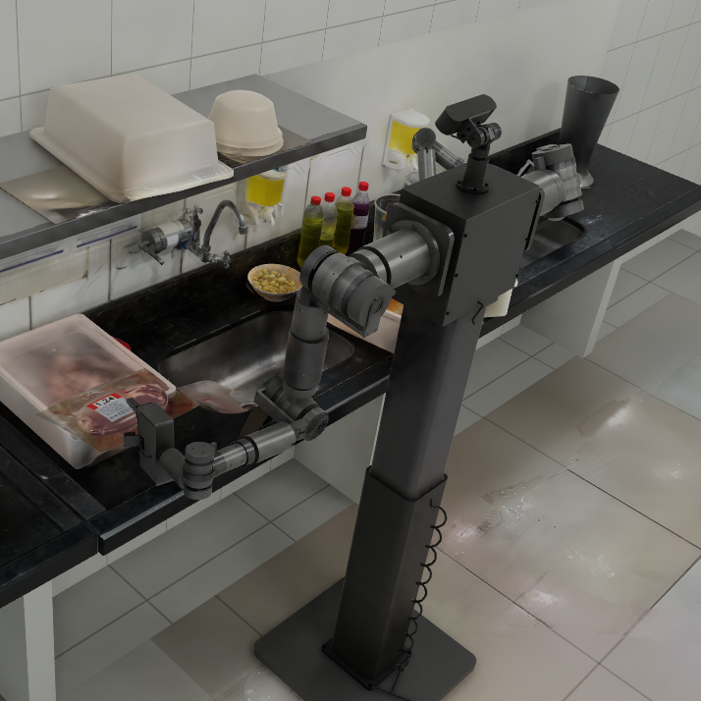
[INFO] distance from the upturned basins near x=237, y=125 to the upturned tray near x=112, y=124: 0.31 metres
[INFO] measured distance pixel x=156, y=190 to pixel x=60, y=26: 0.46 metres
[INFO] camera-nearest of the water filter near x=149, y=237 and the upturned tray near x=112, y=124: the upturned tray
